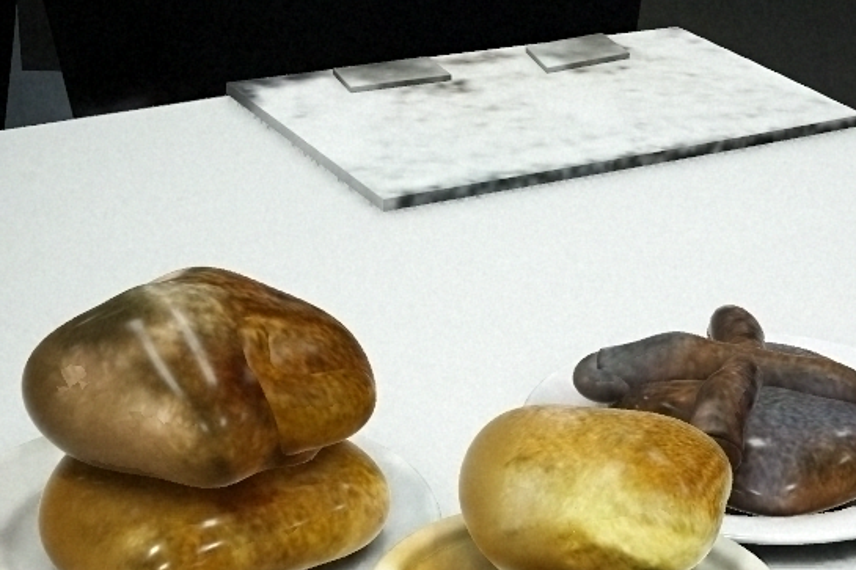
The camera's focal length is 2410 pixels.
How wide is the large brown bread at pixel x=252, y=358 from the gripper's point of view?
Roughly 11.8 cm.
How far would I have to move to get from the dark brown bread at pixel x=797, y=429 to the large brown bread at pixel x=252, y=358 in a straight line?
21.7 cm
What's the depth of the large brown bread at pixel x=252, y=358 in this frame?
About 84.7 cm.
